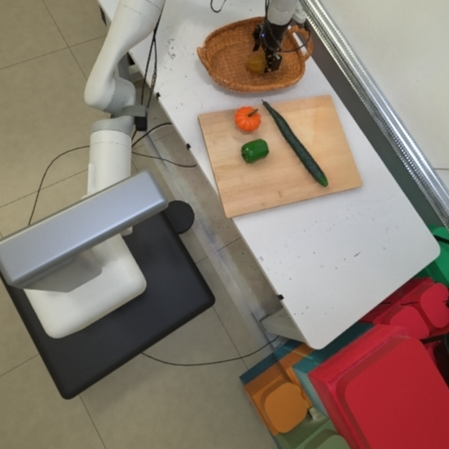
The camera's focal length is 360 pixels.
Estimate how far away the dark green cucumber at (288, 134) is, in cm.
121.7
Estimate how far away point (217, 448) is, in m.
1.455
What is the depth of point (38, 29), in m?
1.755
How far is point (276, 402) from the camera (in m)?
1.223
